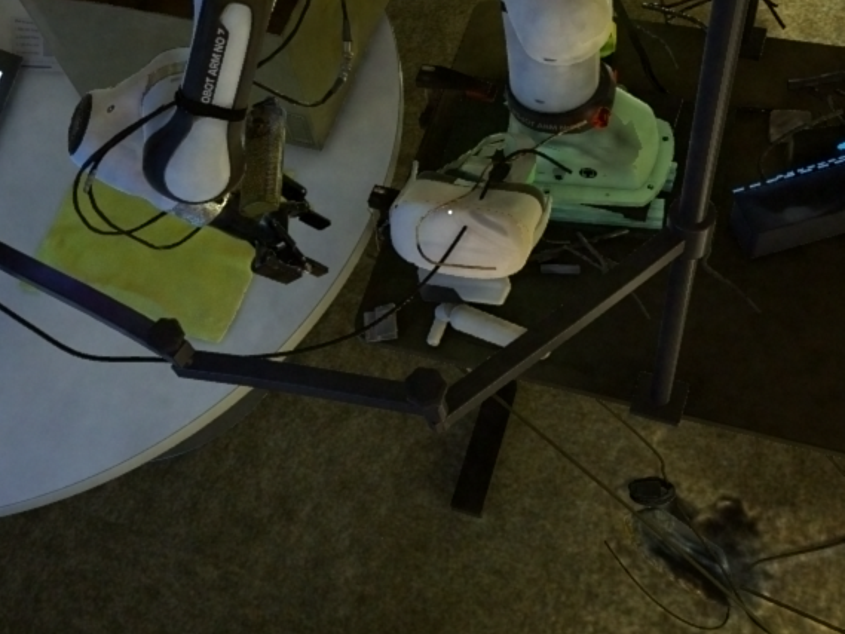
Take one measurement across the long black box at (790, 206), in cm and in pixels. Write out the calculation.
Physical size ~ 8.5 cm
Edges: (783, 181), (801, 244)
Size in the image = sqrt((801 - 783)**2 + (244 - 181)**2) = 66 px
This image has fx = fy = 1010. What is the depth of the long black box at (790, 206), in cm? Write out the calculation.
Distance = focal length * physical size / size in the image = 1010 * 8.5 / 66 = 130.1 cm
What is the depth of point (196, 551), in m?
2.06
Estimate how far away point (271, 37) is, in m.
1.40
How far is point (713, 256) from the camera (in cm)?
130.8
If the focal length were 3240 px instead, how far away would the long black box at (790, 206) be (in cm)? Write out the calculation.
Distance = focal length * physical size / size in the image = 3240 * 8.5 / 66 = 417.3 cm
